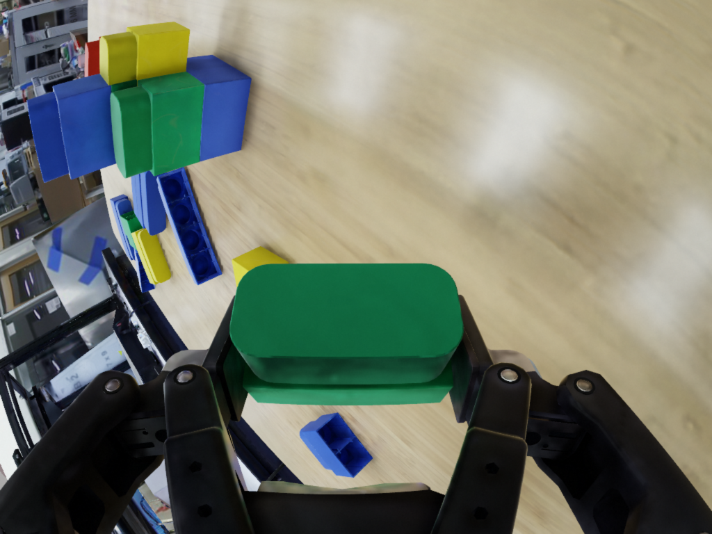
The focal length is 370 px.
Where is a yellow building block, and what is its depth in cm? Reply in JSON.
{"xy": [140, 62], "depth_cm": 18.5}
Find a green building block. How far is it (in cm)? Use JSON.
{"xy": [375, 313], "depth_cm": 9.2}
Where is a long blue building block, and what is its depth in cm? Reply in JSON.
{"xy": [179, 202], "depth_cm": 37.2}
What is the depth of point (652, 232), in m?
0.11
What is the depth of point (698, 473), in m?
0.12
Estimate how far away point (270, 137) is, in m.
0.24
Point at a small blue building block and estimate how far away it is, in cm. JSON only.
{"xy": [332, 450], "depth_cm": 32.4}
